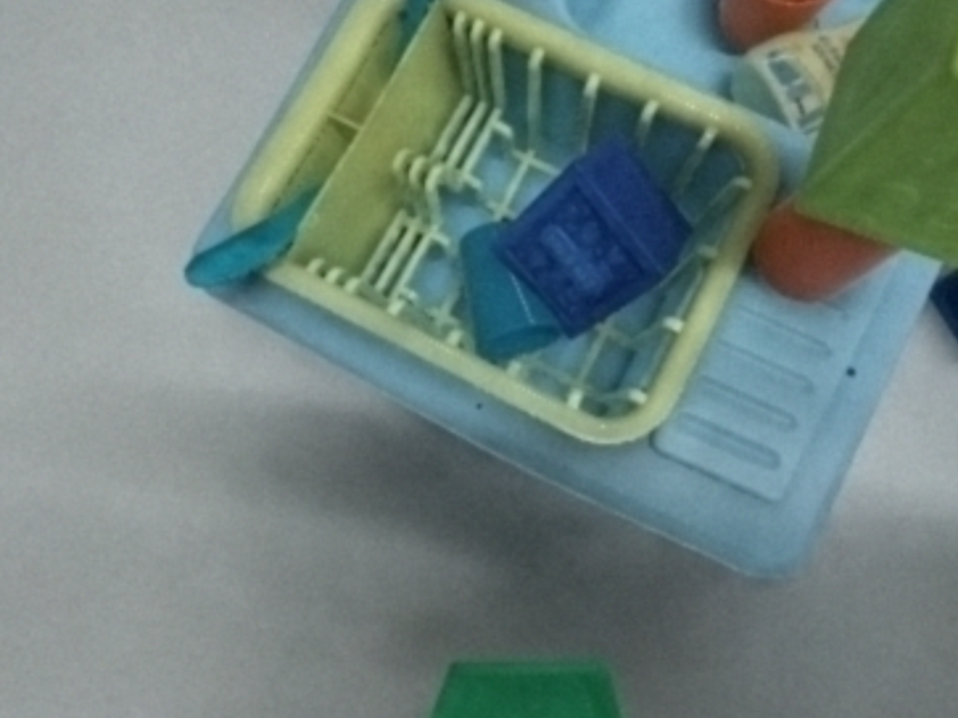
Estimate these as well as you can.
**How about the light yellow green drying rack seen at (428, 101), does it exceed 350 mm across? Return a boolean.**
false

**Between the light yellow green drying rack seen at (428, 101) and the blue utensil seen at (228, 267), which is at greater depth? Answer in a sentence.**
From the camera's viewpoint, the farther of the light yellow green drying rack seen at (428, 101) and the blue utensil seen at (228, 267) is the light yellow green drying rack.

